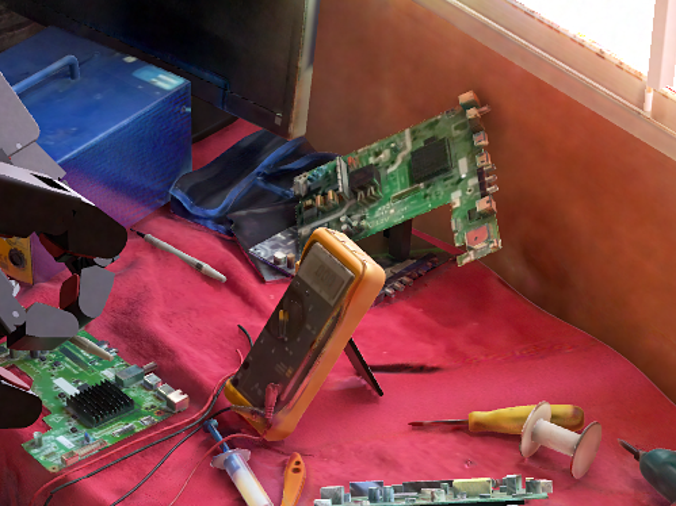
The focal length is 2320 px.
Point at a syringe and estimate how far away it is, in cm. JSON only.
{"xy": [245, 478], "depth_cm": 207.6}
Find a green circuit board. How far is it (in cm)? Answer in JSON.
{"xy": [455, 172], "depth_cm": 234.8}
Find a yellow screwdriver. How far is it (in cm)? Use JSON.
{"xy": [520, 414], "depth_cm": 216.3}
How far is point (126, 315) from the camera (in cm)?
229.3
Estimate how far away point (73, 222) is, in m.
1.507
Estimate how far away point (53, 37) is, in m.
2.468
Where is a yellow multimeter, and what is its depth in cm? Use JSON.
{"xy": [293, 365], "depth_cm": 212.0}
